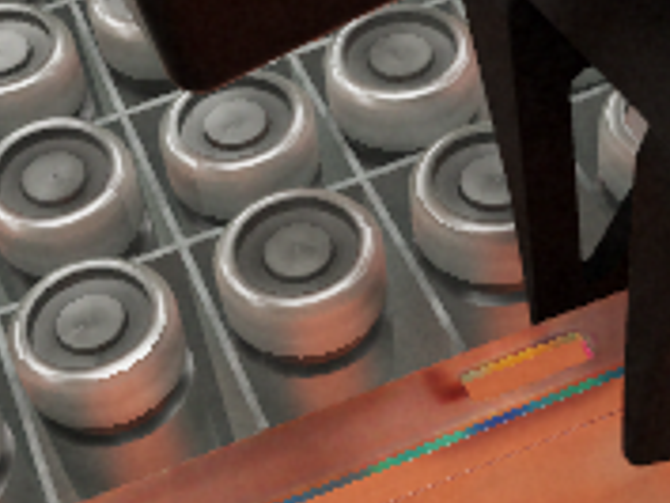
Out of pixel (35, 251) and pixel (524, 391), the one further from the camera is pixel (35, 251).
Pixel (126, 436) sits 27 cm from the camera.
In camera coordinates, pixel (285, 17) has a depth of 16 cm.
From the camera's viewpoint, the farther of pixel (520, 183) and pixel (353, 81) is pixel (353, 81).
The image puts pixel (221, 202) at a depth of 30 cm.
